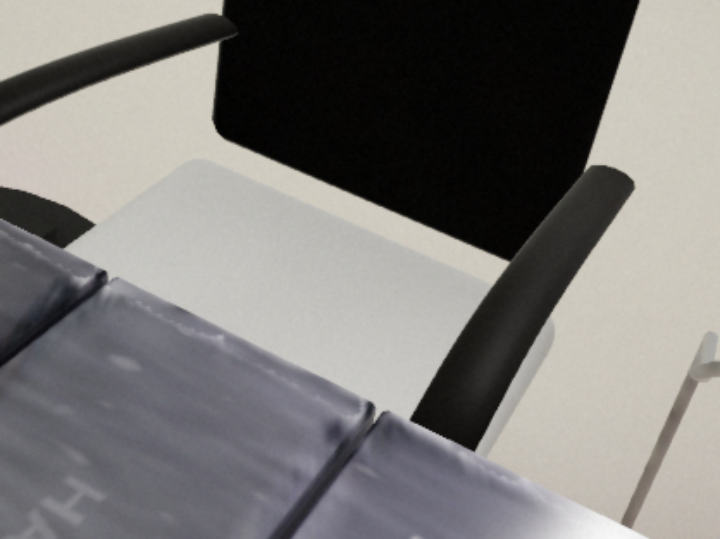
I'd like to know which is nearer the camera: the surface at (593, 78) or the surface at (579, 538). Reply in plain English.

It looks like the surface at (579, 538) is nearer.

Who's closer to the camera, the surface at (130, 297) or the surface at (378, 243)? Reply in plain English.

The surface at (130, 297) is closest.

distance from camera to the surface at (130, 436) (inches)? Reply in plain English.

8.9 in.

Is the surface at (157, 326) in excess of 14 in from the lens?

no

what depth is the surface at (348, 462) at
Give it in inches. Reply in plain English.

About 9.0 in.

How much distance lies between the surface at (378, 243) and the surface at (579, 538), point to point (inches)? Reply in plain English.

It's about 37.5 in.

